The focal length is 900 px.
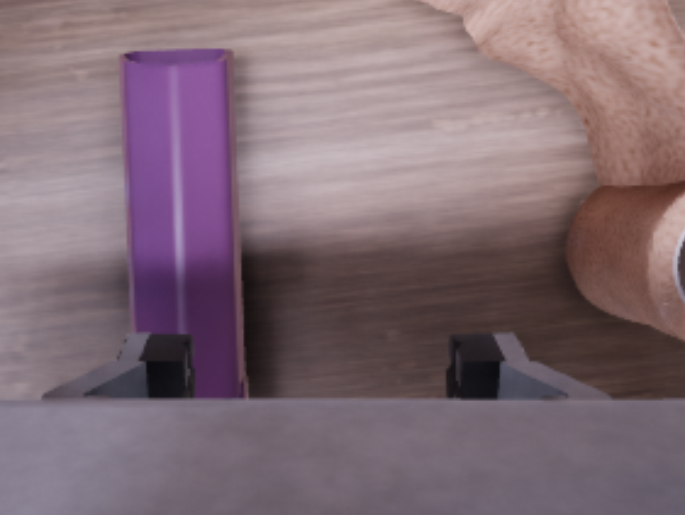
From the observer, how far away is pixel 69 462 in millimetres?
138

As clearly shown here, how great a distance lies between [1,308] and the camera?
314 mm

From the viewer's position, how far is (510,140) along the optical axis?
31.7cm

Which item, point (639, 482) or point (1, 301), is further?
point (1, 301)

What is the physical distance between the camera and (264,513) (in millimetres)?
127

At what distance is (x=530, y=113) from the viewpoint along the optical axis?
317 millimetres

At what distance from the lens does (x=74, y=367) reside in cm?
31.7

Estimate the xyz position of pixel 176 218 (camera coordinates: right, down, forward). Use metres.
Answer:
(-0.053, -0.012, 0.285)

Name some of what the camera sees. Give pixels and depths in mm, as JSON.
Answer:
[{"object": "tan adhesive wrap", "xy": [630, 64], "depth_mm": 264}, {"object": "purple case", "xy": [191, 262], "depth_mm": 287}]

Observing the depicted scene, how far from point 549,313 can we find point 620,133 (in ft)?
0.225

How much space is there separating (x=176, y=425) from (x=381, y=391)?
181mm

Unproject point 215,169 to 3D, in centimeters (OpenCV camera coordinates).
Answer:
(-4.1, -2.8, 28.8)

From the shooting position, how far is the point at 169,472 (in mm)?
136

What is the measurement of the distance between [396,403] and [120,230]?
0.182 metres

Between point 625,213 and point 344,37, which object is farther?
point 344,37

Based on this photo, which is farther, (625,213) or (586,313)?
(586,313)

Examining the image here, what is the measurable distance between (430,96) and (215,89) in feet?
0.251

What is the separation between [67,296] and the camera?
0.314 metres
